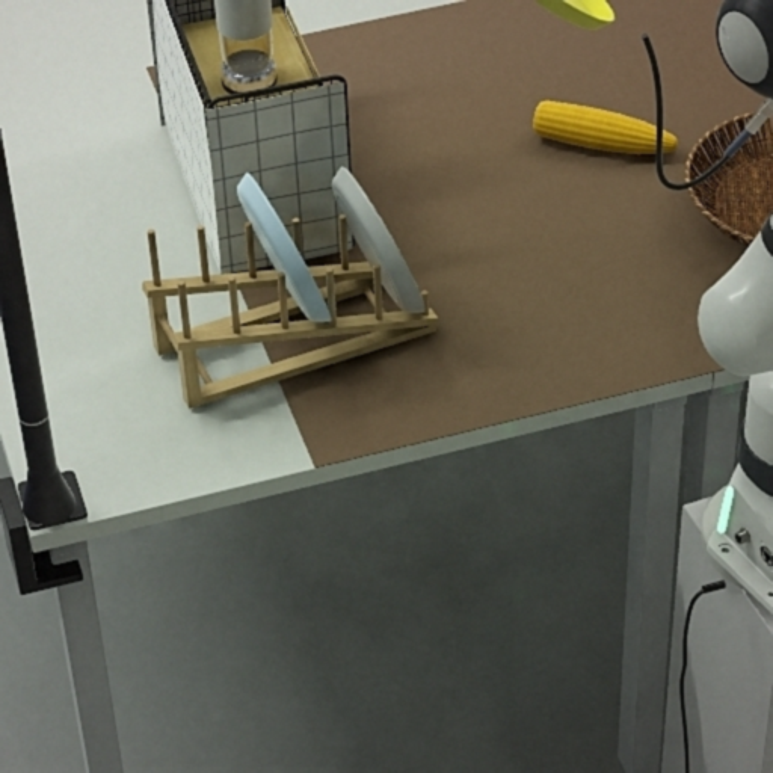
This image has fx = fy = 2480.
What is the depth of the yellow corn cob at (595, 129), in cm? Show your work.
Physical span ~ 5.0 cm
Opposite edges: (591, 149), (600, 109)
Span in the image = sqrt((600 - 591)**2 + (149 - 109)**2) = 41 px
Distance = focal length * physical span / span in the image = 2480 * 5.0 / 41 = 302.4 cm
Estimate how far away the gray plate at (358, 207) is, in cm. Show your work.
Physical span ~ 17.7 cm
Opposite edges: (336, 174), (415, 312)
Span in the image = sqrt((415 - 336)**2 + (312 - 174)**2) = 159 px
Distance = focal length * physical span / span in the image = 2480 * 17.7 / 159 = 276.1 cm
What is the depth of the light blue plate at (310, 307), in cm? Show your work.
Physical span ~ 17.6 cm
Opposite edges: (241, 180), (321, 321)
Span in the image = sqrt((321 - 241)**2 + (321 - 180)**2) = 162 px
Distance = focal length * physical span / span in the image = 2480 * 17.6 / 162 = 269.4 cm
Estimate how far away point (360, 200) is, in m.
2.707
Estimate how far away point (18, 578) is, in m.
2.660
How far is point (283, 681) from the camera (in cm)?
343.3
